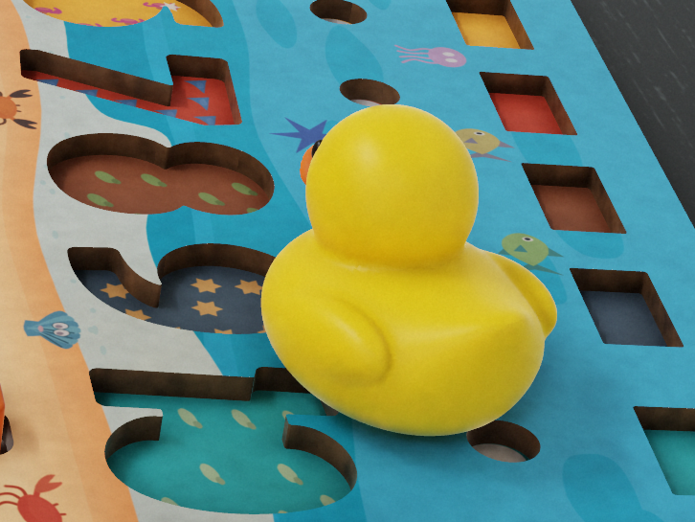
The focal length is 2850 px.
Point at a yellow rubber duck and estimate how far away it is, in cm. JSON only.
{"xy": [379, 182], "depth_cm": 43.3}
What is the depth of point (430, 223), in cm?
43.5
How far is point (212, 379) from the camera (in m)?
0.450
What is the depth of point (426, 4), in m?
0.586
